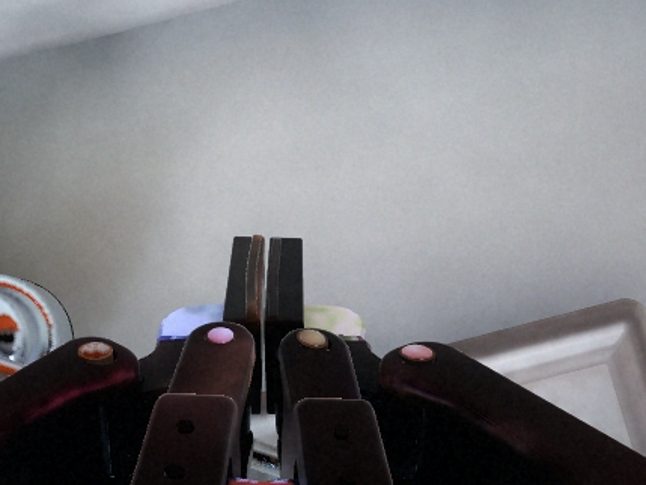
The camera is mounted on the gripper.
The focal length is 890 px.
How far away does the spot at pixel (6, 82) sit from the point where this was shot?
about 28.2 centimetres

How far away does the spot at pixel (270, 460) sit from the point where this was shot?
about 16.4 centimetres

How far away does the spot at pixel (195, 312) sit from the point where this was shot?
about 16.6 centimetres

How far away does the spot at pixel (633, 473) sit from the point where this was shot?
about 12.5 centimetres

